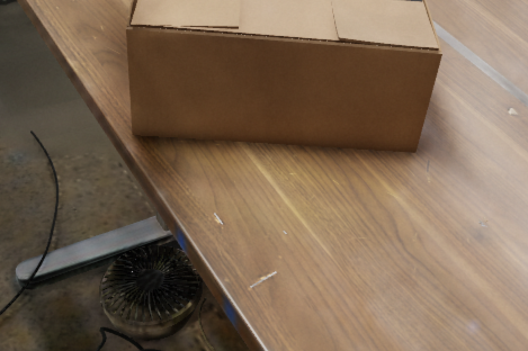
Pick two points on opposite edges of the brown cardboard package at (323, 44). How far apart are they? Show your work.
True span ~ 31.4 cm
Opposite edges: (126, 32), (442, 52)
Span in pixels = sqrt((442 - 126)**2 + (52 - 32)**2) = 317 px
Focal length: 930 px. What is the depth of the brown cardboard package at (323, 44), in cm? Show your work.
Distance = focal length * true span / span in pixels = 930 * 31.4 / 317 = 92.1 cm
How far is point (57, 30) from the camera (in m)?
1.121
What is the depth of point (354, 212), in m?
0.930
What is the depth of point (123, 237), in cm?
201.6
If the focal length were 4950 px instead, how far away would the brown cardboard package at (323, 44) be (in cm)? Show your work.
Distance = focal length * true span / span in pixels = 4950 * 31.4 / 317 = 490.3 cm
